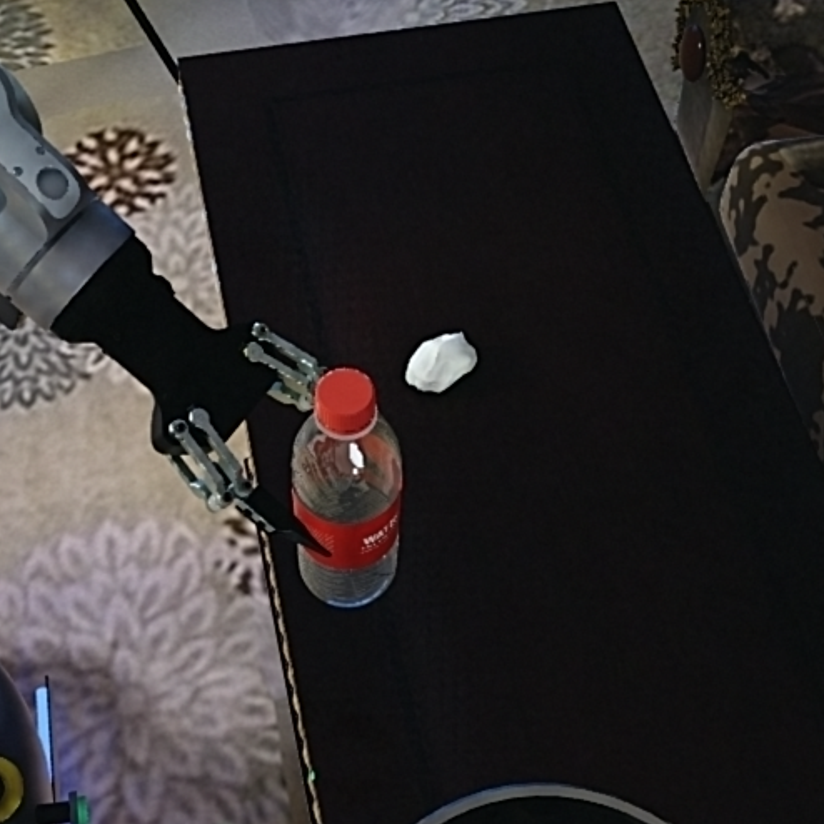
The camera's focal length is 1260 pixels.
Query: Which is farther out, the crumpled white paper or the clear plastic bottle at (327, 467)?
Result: The crumpled white paper.
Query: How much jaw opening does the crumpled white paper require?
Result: Approx. 5.8 centimetres.
